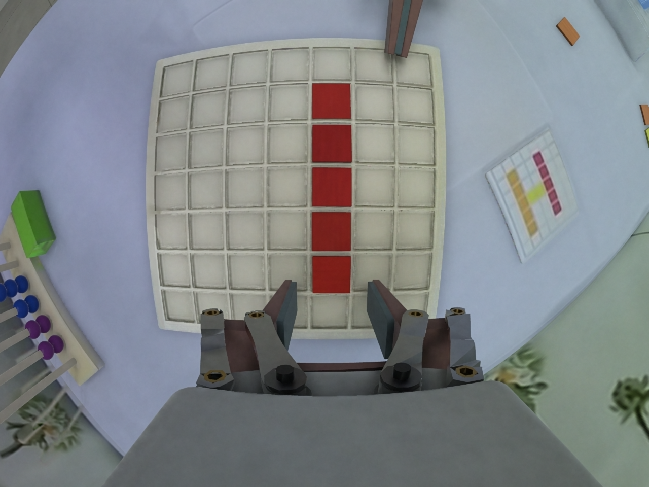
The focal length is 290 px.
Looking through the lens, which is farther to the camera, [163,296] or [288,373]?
[163,296]

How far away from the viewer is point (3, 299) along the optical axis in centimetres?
15.5

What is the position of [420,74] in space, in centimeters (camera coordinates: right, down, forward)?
(6.9, -12.1, 17.7)

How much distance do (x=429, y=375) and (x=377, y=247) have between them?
0.130 m

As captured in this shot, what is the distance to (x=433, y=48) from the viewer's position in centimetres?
17.1

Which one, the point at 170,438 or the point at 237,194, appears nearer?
the point at 170,438

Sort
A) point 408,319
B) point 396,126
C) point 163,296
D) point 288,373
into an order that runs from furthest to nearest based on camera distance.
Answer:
1. point 163,296
2. point 396,126
3. point 408,319
4. point 288,373

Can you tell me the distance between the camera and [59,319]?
7.89 inches

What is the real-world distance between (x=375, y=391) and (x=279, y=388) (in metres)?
0.026

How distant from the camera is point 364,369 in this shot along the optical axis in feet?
0.260

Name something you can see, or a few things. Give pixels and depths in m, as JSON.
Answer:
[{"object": "pattern card", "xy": [546, 188], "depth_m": 0.189}, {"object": "green block", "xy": [30, 206], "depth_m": 0.175}]

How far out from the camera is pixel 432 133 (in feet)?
0.605

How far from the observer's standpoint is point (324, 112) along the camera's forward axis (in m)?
0.180

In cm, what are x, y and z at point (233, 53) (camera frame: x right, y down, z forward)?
(-6.5, -13.8, 17.2)

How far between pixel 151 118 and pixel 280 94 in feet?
0.333

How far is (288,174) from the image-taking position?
19.0 cm

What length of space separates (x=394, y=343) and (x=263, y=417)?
7.9cm

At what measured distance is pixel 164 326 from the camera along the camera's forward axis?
0.206 metres
